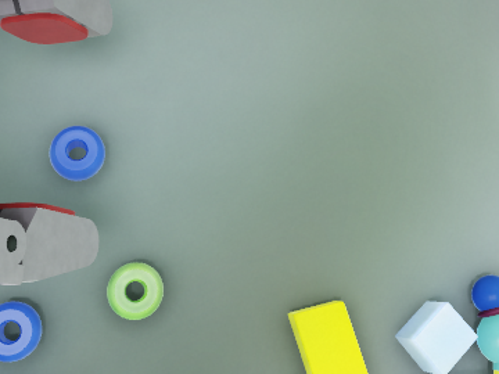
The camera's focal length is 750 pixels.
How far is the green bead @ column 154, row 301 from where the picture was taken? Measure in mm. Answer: 376 millimeters
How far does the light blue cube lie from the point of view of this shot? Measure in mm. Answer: 392 millimeters
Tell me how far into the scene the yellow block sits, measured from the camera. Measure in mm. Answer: 395 millimeters
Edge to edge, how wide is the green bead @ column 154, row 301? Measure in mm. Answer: 27 millimeters
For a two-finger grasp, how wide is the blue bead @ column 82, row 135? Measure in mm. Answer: 28 millimeters
